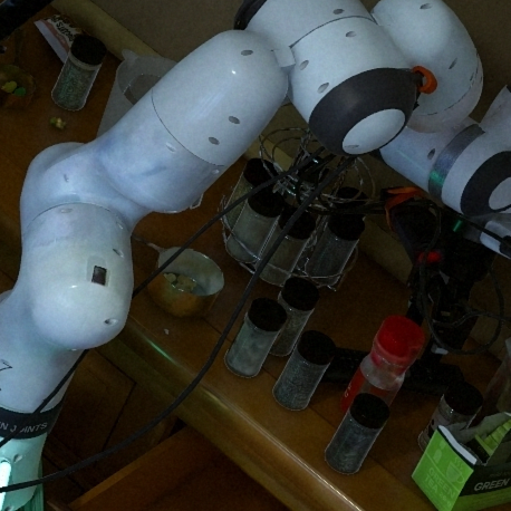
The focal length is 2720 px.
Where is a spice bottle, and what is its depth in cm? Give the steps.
Pixel: (78, 78)
Edge pixels: (59, 75), (90, 88)
Apparent size = sqrt((90 - 59)^2 + (88 - 75)^2) = 34 px
Real size: about 4.3 cm
Distance = focal length * real size / apparent size = 2720 * 4.3 / 34 = 344.0 cm
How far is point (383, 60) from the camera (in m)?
2.635
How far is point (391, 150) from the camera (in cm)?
302.5
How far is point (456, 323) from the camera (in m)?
3.025
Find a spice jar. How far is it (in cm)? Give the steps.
Pixel: (344, 452)
Edge pixels: (334, 434), (366, 452)
Apparent size = sqrt((366 - 334)^2 + (452 - 434)^2) = 37 px
Real size: about 4.2 cm
Distance = focal length * real size / apparent size = 2720 * 4.2 / 37 = 308.8 cm
